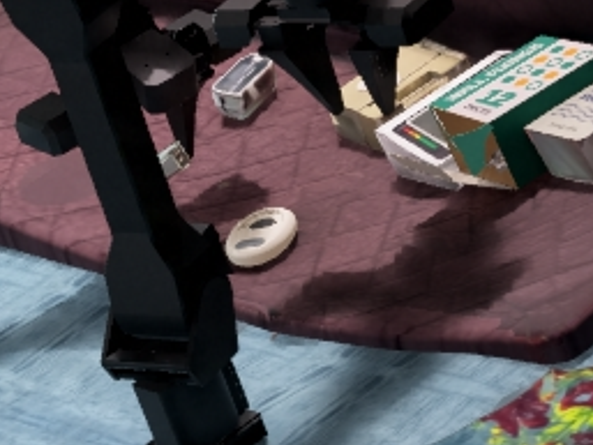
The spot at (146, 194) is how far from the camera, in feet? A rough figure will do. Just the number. 9
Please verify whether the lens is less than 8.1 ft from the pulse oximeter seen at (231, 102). No
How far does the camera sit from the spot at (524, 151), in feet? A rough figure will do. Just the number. 10
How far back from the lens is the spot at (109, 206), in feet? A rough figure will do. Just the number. 9
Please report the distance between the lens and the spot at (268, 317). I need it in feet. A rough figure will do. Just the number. 10
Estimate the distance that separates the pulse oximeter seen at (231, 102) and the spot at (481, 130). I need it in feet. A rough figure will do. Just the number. 1
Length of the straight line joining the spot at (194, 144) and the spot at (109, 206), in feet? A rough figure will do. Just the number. 2
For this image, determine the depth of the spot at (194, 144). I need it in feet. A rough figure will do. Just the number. 11
